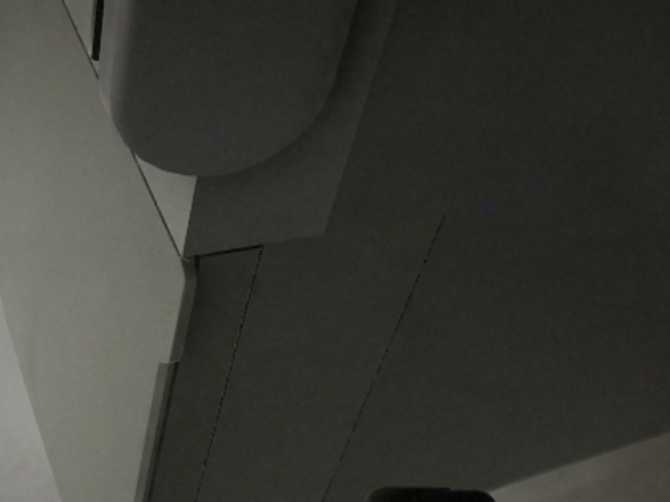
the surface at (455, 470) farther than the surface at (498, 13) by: 103 millimetres
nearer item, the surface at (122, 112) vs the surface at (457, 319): The surface at (122, 112)
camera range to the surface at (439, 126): 138 millimetres
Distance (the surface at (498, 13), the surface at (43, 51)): 93 millimetres
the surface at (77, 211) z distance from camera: 182 millimetres
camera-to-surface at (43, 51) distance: 185 millimetres
